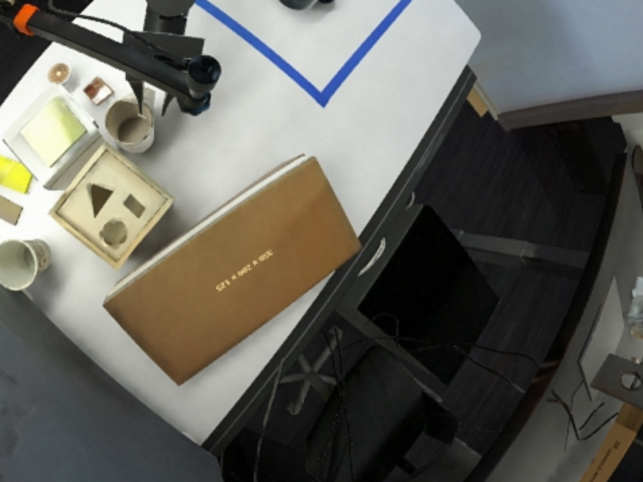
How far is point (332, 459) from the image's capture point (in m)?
1.05

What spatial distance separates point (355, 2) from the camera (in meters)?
0.75

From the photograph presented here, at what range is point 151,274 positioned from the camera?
471mm

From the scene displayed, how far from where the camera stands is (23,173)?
18.70 inches

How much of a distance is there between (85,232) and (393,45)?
79.9 cm

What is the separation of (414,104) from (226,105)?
0.46m

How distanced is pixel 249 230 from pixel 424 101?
59.8cm

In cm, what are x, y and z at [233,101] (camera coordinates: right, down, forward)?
(-16.3, -27.3, 64.9)

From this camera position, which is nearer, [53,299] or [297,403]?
[53,299]

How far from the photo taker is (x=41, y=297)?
0.52m

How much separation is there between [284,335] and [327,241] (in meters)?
0.25

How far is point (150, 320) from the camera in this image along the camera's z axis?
48.2cm

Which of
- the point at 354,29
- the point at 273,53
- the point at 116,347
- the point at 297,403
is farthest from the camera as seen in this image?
the point at 297,403

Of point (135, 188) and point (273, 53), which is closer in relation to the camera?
point (135, 188)

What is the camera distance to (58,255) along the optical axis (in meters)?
0.53

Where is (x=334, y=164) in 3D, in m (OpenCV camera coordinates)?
(0.030, -0.162, 0.753)

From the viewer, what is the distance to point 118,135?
1.827 ft
